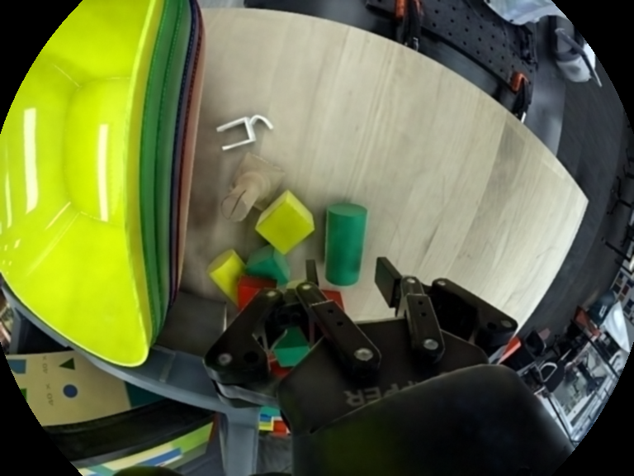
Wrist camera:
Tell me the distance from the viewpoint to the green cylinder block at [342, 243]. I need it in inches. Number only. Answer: 6.4
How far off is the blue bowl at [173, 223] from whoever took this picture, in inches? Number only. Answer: 3.3
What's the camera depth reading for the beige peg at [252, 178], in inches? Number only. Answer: 5.5
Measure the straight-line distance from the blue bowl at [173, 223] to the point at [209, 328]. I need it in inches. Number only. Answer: 4.9
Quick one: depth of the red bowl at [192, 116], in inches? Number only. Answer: 2.9
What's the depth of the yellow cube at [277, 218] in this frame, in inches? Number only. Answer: 5.9
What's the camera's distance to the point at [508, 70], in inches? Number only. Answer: 7.6
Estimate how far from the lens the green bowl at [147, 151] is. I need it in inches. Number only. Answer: 2.0
